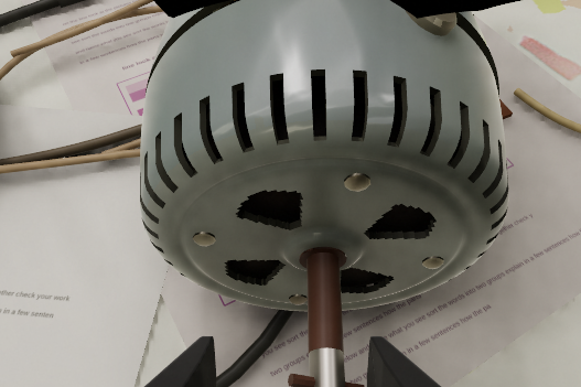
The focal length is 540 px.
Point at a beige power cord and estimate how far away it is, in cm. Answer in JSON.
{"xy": [63, 38], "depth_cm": 24.2}
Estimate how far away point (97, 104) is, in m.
0.237
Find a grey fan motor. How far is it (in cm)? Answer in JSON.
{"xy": [408, 183], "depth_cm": 11.4}
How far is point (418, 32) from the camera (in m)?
0.116
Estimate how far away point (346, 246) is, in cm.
13.1
